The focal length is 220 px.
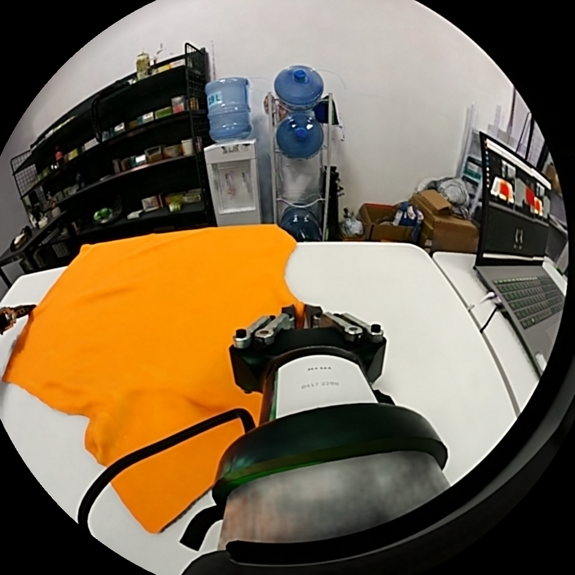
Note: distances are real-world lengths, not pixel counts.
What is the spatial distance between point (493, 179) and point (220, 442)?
518mm

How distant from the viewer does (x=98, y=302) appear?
250 millimetres

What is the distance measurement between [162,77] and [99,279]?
1371 mm

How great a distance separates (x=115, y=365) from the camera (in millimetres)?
179

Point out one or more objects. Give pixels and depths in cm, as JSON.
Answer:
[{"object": "water jug", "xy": [296, 92], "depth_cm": 79.4}, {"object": "grey laptop", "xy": [514, 212], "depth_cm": 24.1}]

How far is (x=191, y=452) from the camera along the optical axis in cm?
13.0

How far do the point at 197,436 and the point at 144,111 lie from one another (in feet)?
6.66

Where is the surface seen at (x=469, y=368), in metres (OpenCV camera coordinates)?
(0.206, 0.091, 0.173)

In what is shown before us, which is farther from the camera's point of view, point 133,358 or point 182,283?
point 182,283

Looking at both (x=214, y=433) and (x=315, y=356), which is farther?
(x=214, y=433)

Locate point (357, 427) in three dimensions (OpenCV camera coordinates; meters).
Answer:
(0.014, 0.027, 0.035)

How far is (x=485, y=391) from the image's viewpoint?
149 mm

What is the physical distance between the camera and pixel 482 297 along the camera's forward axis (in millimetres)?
249

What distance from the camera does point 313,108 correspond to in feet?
3.09

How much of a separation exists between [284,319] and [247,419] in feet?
0.25

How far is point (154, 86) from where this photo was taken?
0.82 metres

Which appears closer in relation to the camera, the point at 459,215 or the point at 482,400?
the point at 482,400

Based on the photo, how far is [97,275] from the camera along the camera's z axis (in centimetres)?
30.1
